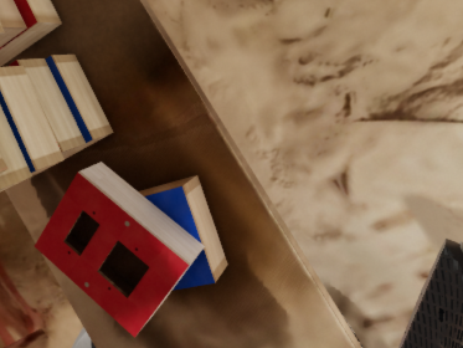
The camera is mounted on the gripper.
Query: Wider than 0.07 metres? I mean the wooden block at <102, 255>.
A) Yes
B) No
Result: A)
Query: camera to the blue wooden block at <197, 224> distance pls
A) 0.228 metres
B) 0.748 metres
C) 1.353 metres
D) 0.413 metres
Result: D)
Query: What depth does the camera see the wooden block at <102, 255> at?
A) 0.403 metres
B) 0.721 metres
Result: A)
